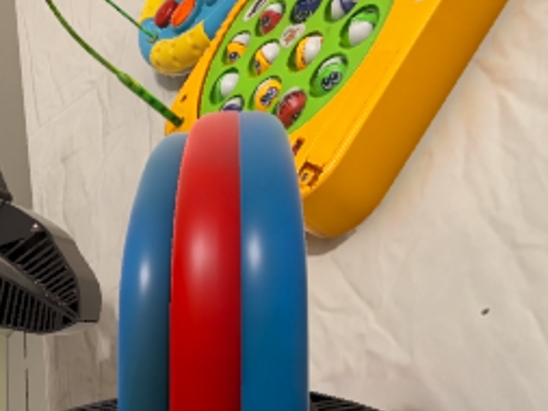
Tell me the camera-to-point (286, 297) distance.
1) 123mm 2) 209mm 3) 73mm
1) 123mm

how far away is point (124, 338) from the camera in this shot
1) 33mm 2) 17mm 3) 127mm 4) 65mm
3) 127mm

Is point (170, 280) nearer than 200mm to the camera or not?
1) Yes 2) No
1) Yes

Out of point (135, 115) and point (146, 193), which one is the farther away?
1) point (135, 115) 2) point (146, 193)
1) point (135, 115)

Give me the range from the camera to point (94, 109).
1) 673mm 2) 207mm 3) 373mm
1) 673mm

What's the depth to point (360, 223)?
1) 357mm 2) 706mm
1) 357mm

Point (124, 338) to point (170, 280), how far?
12mm.

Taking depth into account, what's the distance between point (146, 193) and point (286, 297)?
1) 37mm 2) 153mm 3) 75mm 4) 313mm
1) 37mm

